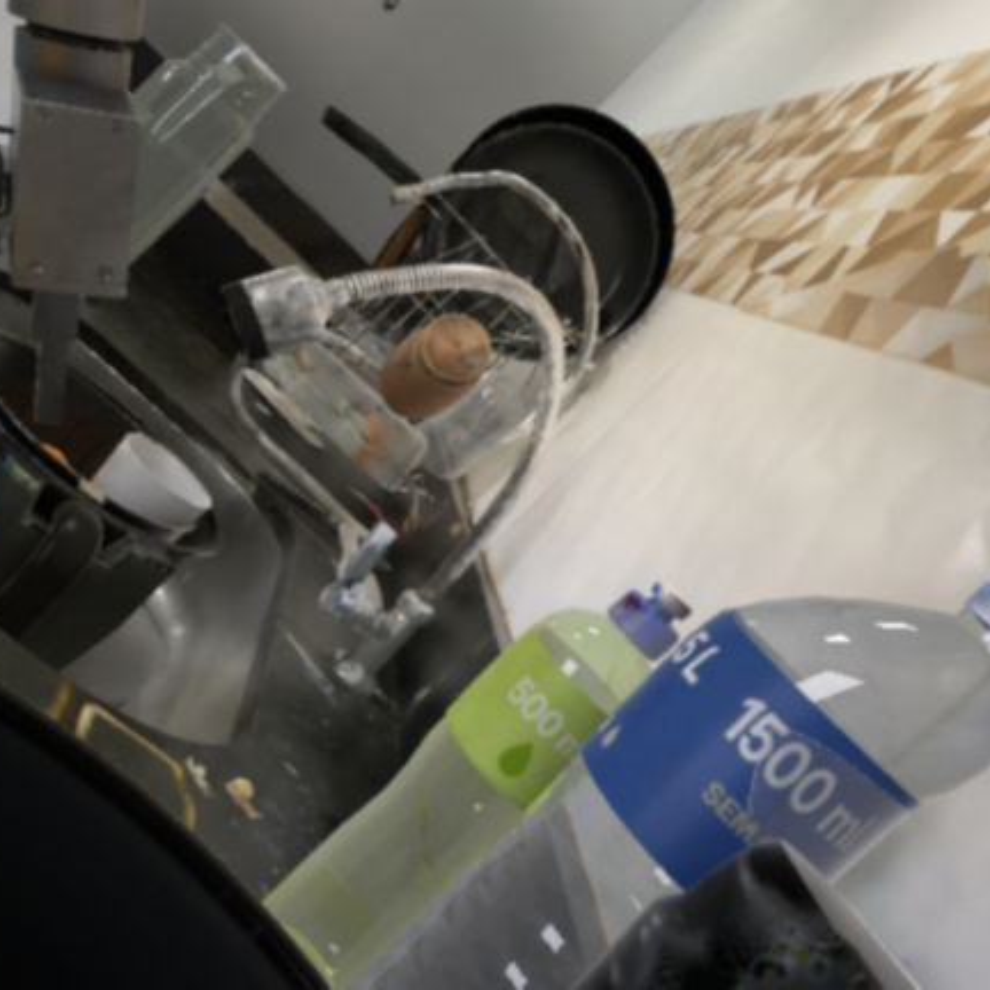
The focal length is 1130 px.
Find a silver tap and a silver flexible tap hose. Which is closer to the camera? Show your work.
Silver tap: pixel (413, 615), depth ~ 82.4 cm
Silver flexible tap hose: pixel (301, 317), depth ~ 61.1 cm
Comparison: 61.1 < 82.4
Answer: silver flexible tap hose
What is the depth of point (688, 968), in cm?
25.2
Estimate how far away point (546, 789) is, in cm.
46.1
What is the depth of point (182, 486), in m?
0.931
